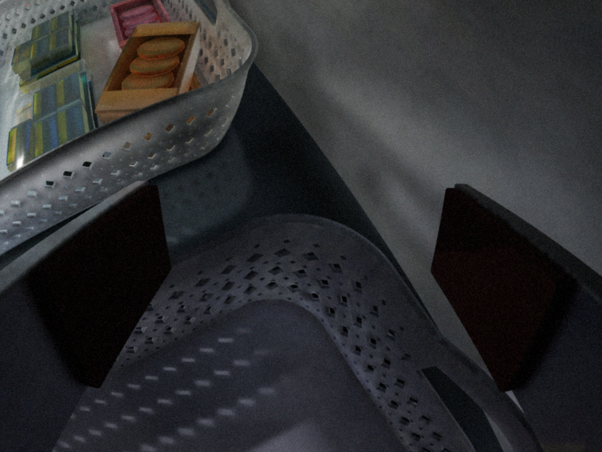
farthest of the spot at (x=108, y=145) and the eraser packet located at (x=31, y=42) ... the eraser packet located at (x=31, y=42)
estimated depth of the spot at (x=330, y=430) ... 145 millimetres
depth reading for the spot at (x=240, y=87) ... 158 millimetres
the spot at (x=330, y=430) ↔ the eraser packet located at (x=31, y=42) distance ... 366 millimetres
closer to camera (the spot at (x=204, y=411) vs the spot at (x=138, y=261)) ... the spot at (x=138, y=261)
